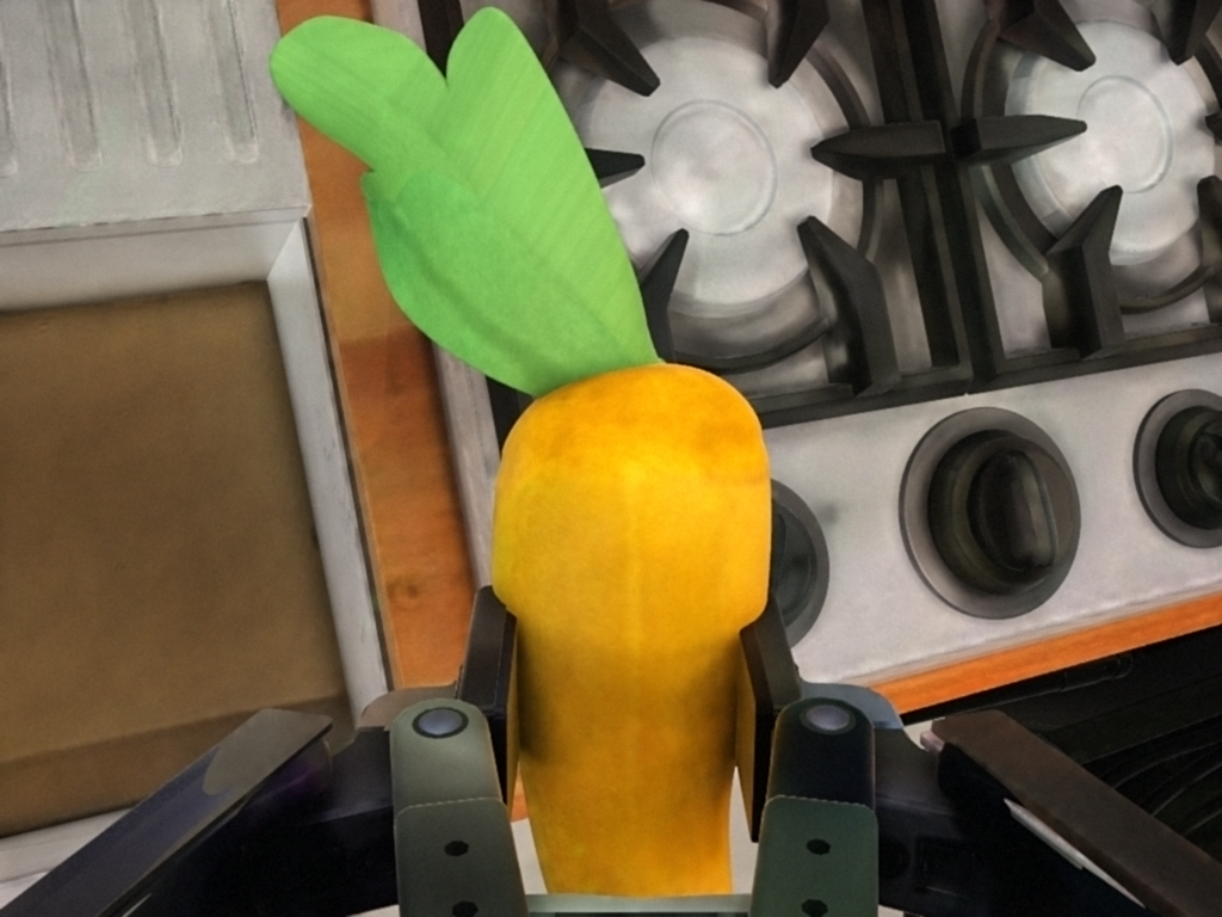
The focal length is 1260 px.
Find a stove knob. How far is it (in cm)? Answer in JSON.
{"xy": [995, 515], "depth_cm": 34.2}
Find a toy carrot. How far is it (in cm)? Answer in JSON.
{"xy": [474, 242], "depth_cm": 18.3}
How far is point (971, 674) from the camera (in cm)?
37.1
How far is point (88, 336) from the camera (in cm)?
38.7
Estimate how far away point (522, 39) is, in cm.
17.7
